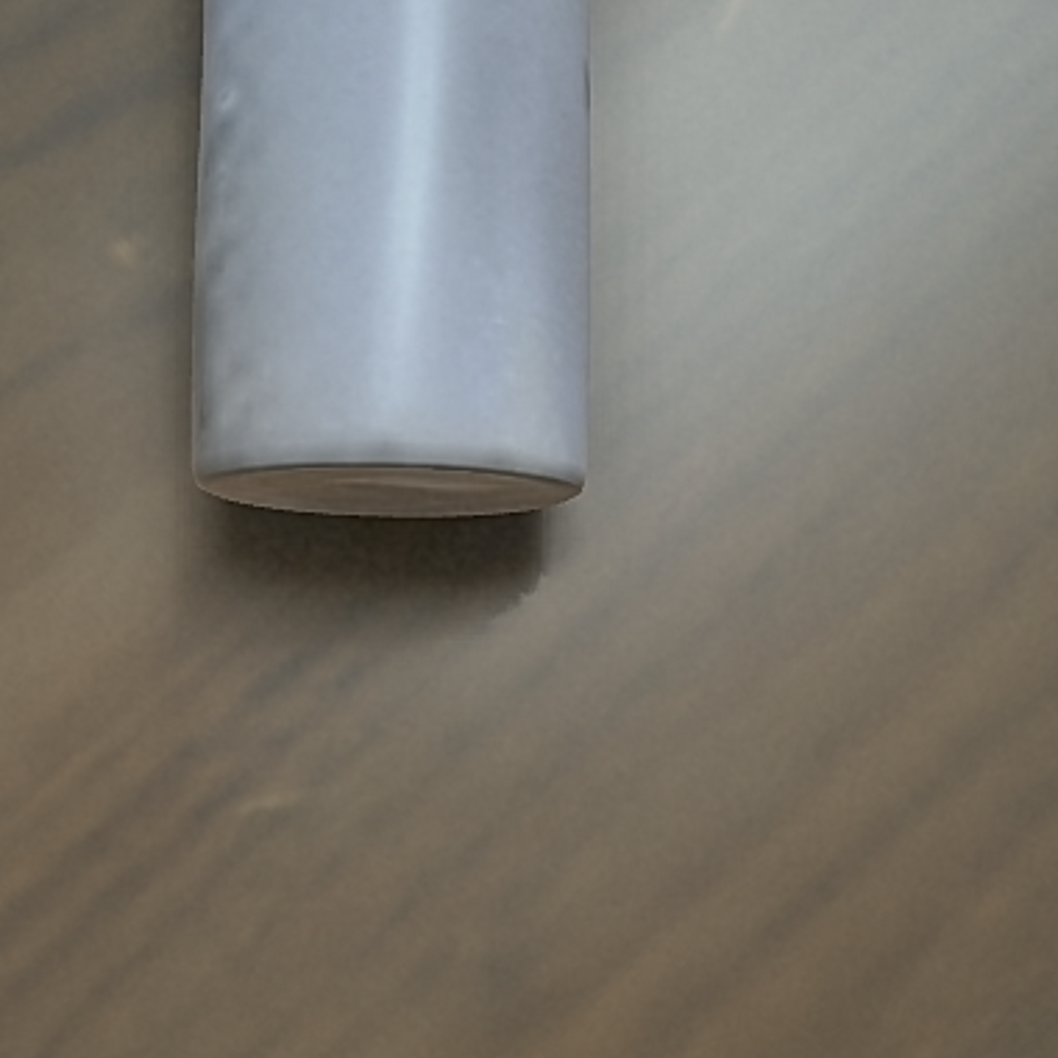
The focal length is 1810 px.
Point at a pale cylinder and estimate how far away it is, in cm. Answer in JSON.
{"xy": [335, 59], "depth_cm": 14.7}
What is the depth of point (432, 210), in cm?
14.7
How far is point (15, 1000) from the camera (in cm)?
17.4
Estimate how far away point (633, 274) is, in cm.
17.6
